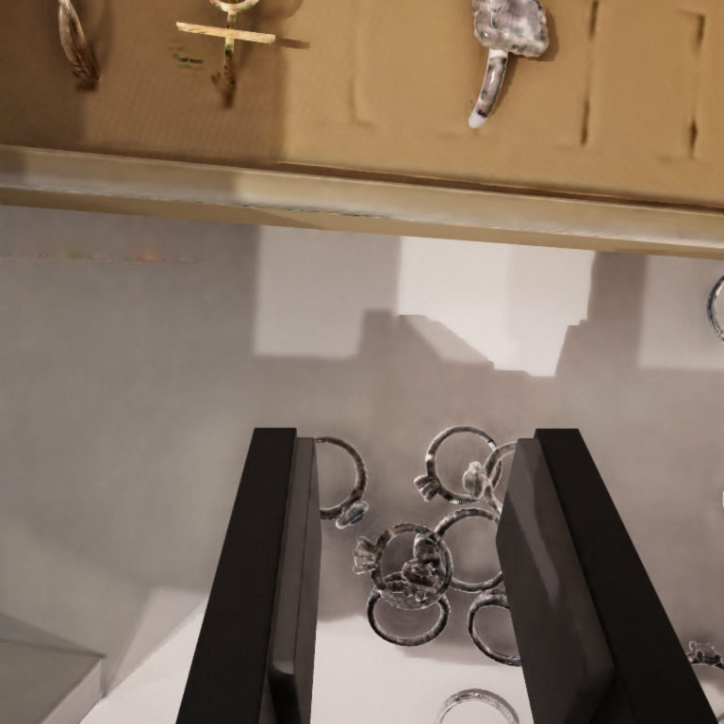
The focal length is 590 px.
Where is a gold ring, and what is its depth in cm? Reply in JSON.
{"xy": [245, 5], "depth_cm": 8.1}
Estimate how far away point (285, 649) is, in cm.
6.6
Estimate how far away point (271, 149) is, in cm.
9.2
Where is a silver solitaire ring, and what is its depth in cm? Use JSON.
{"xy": [425, 485], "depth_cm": 14.4}
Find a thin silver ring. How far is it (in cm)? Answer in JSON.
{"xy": [495, 704], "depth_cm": 14.9}
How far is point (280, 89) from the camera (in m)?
0.092
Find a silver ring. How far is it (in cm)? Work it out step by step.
Pixel: (370, 556)
Edge pixels: (379, 538), (442, 595)
Size in pixels = √((442 − 379)² + (595 − 538)²) = 85 px
Actual size ≈ 2.0 cm
Distance = focal length × actual size ÷ size in pixels = 590 × 2.0 ÷ 85 = 13.9 cm
